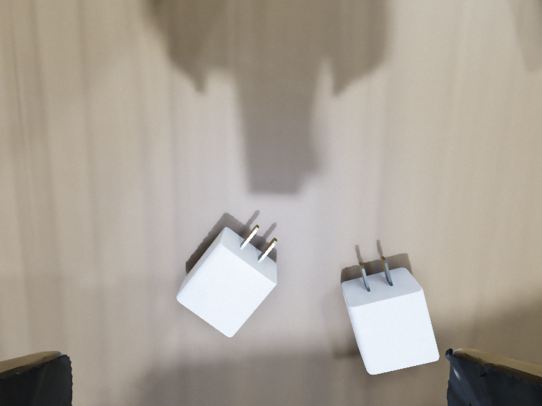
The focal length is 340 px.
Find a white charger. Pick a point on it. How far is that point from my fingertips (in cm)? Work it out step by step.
Where the fingertips would meet: pixel (259, 384), depth ≈ 6.0 cm
White charger: pixel (400, 327), depth ≈ 18.1 cm
Ahead = object depth - fingertip depth = 18.1 - 6.0 = 12.1 cm
Right of the fingertips ≈ 7.8 cm
Down from the fingertips ≈ 5.3 cm
Straight-line distance = sqrt(ahead^2 + right^2 + down^2) = sqrt(12.1^2 + 7.8^2 + 5.3^2) = 15.3 cm
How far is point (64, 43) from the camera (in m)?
0.193
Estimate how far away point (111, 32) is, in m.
0.191
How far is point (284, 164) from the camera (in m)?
0.197
